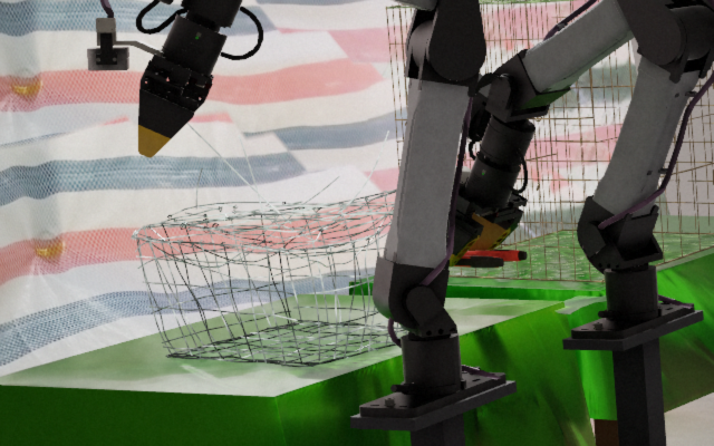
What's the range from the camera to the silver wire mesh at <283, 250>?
10.7 feet.

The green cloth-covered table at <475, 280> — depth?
12.5 feet.

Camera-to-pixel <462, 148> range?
9.9 feet.

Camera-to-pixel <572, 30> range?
11.1 feet.

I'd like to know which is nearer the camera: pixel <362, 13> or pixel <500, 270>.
Pixel <500, 270>.

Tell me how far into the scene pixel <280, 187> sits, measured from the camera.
14.7 feet.

